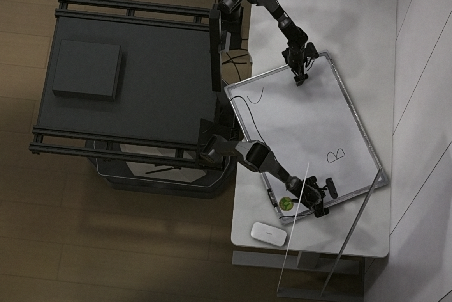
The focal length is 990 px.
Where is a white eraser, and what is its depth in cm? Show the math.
Location: (279, 237)
Endpoints: (252, 228), (285, 239)
Span in the image = sqrt((285 - 252)**2 + (239 - 228)**2) = 35 px
Real span ~ 13.0 cm
Depth = focal length * real span / span in the image = 990 * 13.0 / 35 = 367.7 cm
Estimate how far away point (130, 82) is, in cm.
395.2
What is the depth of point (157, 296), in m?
4.397
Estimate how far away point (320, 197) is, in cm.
360.9
